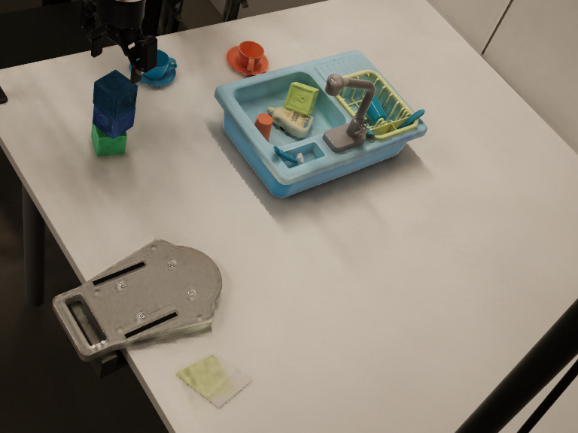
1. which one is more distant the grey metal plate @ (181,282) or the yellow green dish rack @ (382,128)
the yellow green dish rack
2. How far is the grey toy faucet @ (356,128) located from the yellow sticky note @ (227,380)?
56 cm
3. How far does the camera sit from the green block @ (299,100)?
158 cm
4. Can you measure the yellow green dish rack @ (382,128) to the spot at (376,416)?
61 cm
